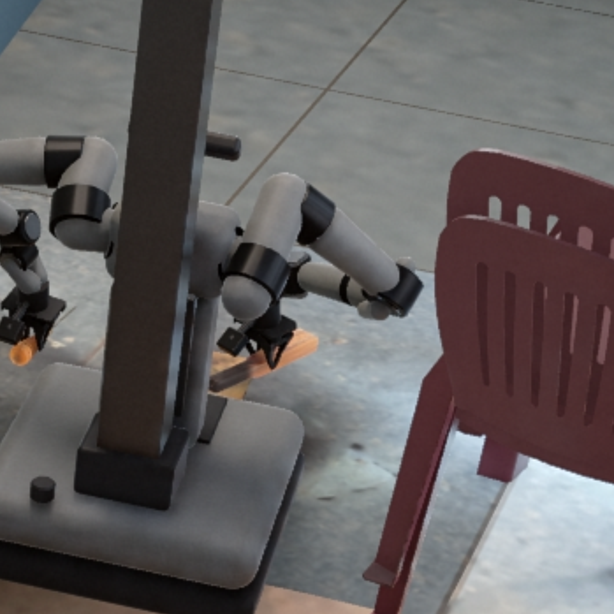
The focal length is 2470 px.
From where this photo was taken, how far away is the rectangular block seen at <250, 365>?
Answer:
4.45 metres
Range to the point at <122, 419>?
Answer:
3.88 metres
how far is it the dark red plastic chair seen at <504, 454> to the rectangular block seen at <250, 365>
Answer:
0.49 metres
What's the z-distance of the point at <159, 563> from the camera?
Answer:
3.89 metres
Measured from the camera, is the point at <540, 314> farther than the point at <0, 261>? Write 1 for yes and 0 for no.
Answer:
0
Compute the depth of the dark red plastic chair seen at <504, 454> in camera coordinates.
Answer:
4.46 metres
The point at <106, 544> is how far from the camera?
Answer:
3.90 metres
